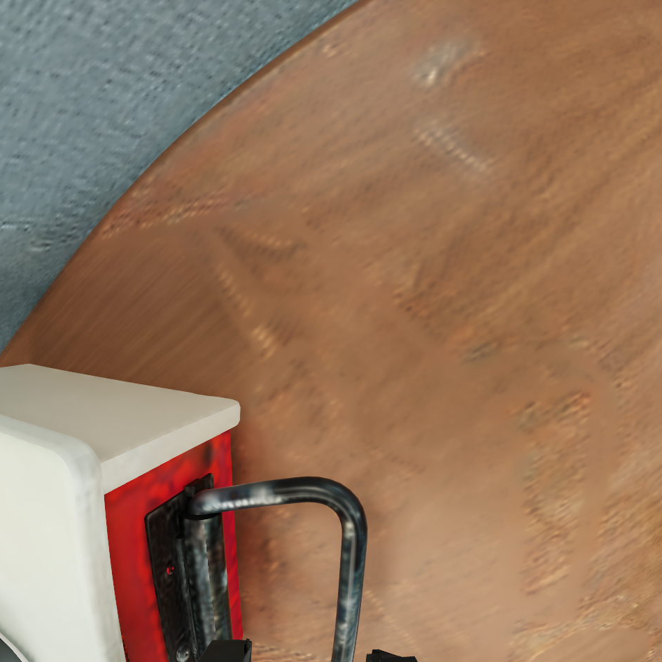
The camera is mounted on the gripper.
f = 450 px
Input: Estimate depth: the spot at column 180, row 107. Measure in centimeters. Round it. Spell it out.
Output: seventeen centimetres
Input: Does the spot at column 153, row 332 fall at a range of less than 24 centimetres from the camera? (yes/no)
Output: yes
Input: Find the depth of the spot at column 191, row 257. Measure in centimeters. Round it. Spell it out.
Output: eighteen centimetres
